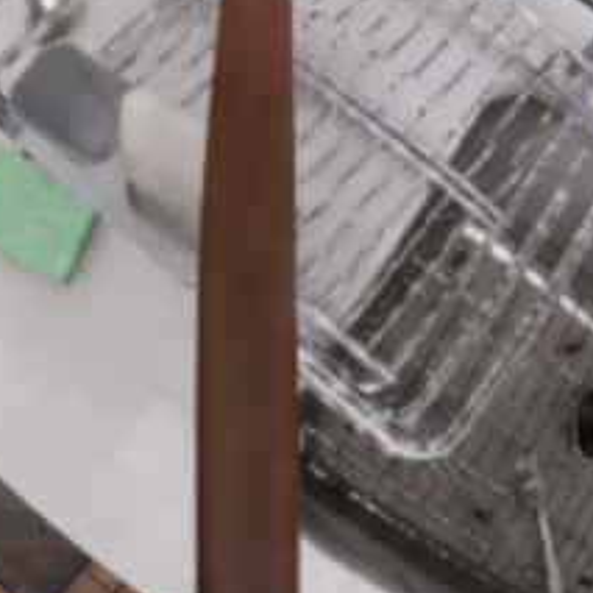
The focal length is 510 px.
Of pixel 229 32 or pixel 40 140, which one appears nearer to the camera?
pixel 229 32

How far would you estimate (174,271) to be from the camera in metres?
0.20

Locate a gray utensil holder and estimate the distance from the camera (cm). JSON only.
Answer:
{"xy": [57, 90], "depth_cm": 23.4}

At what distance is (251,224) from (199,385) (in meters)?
0.03

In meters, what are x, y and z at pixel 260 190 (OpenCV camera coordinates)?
(-0.006, -0.017, 0.081)

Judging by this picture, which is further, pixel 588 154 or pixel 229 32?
pixel 588 154

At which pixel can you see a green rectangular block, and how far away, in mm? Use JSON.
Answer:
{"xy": [34, 212], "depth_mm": 304}

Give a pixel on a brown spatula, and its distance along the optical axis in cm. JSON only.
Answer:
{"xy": [243, 321], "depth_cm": 7.3}

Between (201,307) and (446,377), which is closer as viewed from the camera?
(201,307)

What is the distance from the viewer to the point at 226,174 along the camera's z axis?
0.269ft

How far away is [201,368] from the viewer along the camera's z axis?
0.231 feet

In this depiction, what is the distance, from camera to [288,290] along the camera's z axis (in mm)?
75

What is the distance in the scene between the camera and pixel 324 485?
1.690 feet

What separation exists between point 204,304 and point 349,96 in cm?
29.7

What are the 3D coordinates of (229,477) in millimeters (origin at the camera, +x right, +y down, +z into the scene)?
(-9, 24, 65)

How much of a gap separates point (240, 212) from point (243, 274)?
0.01 metres

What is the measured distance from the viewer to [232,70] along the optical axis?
9.0 cm

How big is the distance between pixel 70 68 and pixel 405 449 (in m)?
0.24

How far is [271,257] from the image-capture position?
7.7 centimetres

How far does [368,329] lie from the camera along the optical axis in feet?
1.78
